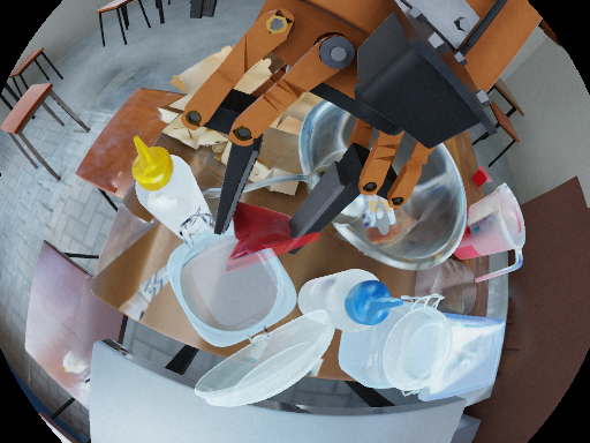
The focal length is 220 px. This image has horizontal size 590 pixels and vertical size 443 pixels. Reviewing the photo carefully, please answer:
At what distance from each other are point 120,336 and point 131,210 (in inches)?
11.77

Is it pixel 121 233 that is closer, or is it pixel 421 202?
pixel 121 233

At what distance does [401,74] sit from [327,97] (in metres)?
0.04

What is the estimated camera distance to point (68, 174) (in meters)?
0.79

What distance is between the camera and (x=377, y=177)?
8.8cm

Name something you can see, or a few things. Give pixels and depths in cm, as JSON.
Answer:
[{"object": "steel mixing bowl", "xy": [426, 199], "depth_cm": 32.2}, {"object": "jar", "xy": [391, 354], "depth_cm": 16.3}, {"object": "red sachet", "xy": [263, 226], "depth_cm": 13.1}]

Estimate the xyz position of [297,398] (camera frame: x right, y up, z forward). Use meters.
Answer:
(0.012, -0.752, 0.730)

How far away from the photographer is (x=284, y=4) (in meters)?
0.04

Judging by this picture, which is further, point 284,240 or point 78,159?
point 78,159

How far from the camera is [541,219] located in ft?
1.72

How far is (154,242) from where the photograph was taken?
0.25m

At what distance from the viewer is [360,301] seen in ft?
0.46

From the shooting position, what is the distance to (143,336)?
2.241 ft

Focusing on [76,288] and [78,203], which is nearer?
[76,288]

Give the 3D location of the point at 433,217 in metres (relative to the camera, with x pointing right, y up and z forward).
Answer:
(0.216, 0.006, 0.298)

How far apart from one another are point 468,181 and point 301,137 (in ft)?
1.57

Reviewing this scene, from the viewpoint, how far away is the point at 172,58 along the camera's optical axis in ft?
3.94

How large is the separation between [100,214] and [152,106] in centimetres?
67.2
